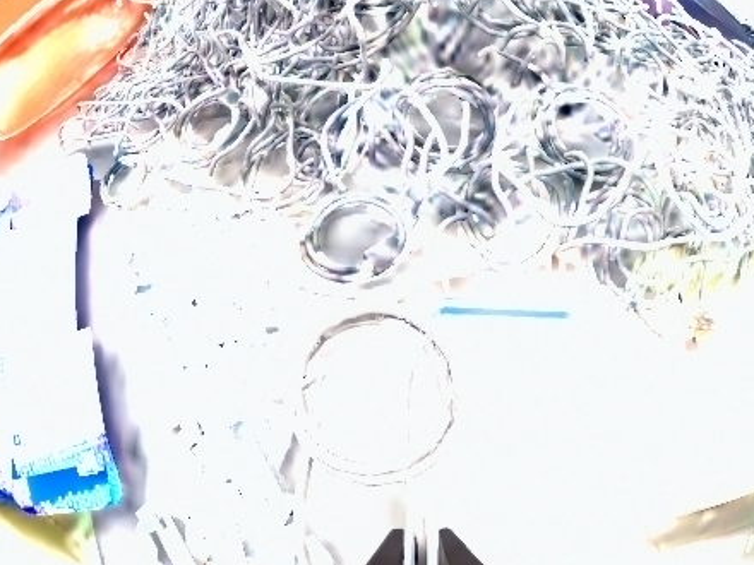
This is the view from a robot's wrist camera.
Tell the distance of the fingers tips to the yellow sheet near x=751, y=370. Tell me briefly.
About 197 millimetres straight-line.
Which is the closer one to the gripper tips, the coiled cable near x=401, y=250 or the flat carton near x=50, y=422? Tell me briefly.
The coiled cable.
